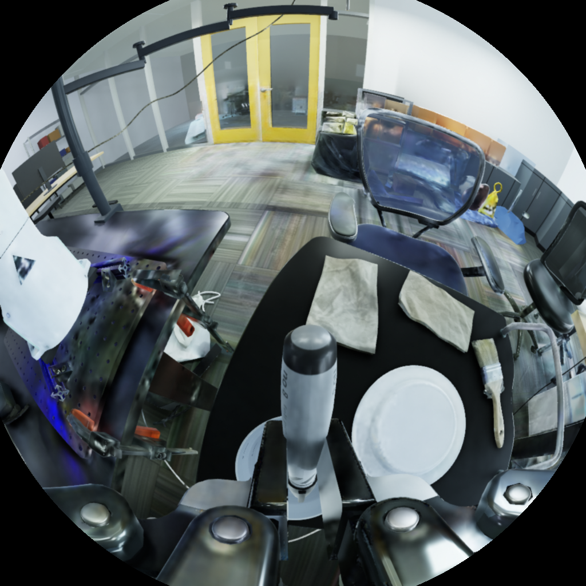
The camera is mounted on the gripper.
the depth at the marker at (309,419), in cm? Around 3.6 cm.
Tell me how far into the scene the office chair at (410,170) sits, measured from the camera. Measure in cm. Around 74.1 cm.
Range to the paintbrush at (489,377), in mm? Around 244 mm.
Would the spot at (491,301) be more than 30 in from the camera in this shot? Yes.
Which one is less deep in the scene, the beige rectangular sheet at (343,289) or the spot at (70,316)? The spot at (70,316).
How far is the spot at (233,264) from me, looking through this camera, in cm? Around 133.3 cm.
